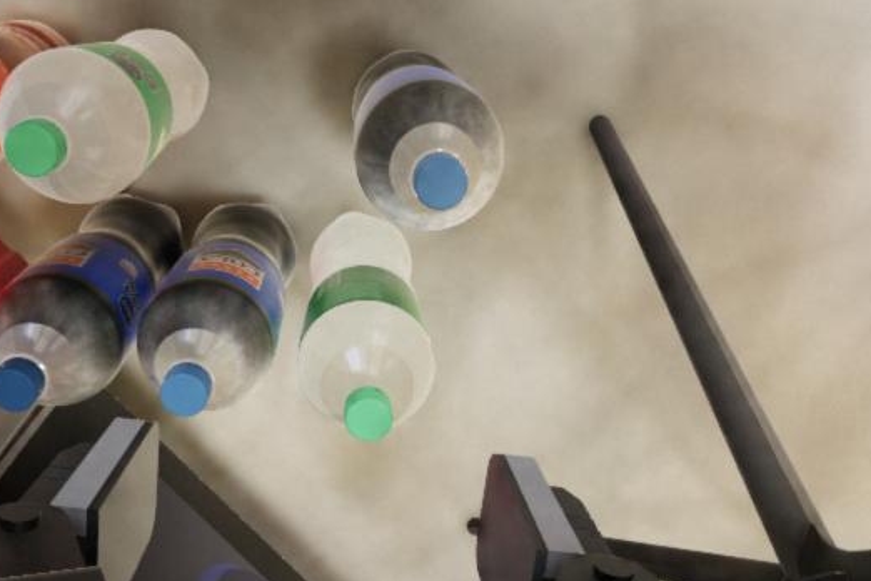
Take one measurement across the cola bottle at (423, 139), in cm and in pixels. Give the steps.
Actual size ≈ 9.0 cm
Edges: (367, 196), (473, 90)
Apparent size = √((473 − 367)² + (196 − 90)²) = 150 px
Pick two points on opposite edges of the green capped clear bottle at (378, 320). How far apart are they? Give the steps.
Actual size ≈ 8.3 cm
Edges: (304, 320), (425, 320)
Apparent size = 425 − 304 = 121 px
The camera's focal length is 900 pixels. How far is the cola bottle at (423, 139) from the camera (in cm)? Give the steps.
Depth = focal length × actual size ÷ apparent size = 900 × 9.0 ÷ 150 = 54.0 cm
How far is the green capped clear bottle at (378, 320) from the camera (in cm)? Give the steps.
Depth = focal length × actual size ÷ apparent size = 900 × 8.3 ÷ 121 = 61.7 cm
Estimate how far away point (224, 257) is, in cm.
64.0
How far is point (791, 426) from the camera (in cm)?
92.1
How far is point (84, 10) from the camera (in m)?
0.780
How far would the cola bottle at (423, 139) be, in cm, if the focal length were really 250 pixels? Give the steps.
Depth = focal length × actual size ÷ apparent size = 250 × 9.0 ÷ 150 = 15.0 cm
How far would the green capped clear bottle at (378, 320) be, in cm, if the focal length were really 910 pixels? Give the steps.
Depth = focal length × actual size ÷ apparent size = 910 × 8.3 ÷ 121 = 62.4 cm
